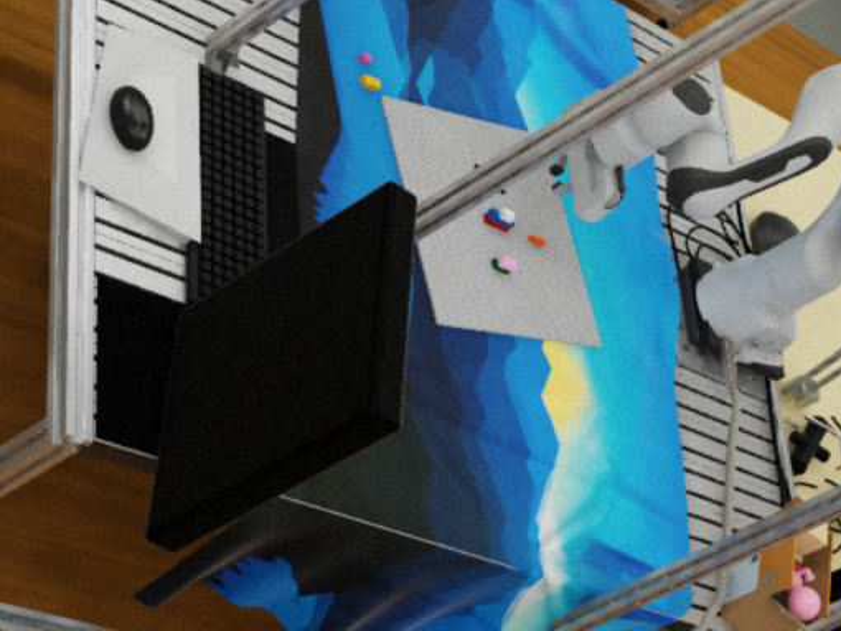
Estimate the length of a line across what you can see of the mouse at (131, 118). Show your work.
Real size: about 9.0 cm
Edge pixels: (121, 87), (142, 149)
Size in pixels = sqrt((142 - 121)^2 + (149 - 87)^2) = 65 px
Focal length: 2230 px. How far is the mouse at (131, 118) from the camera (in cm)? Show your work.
Distance from the camera = focal length * real size / size in pixels = 2230 * 9.0 / 65 = 308.8 cm
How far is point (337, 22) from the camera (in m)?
3.408
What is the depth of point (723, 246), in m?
3.994
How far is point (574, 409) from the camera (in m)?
3.424
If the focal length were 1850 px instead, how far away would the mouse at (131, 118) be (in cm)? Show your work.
Distance from the camera = focal length * real size / size in pixels = 1850 * 9.0 / 65 = 256.2 cm
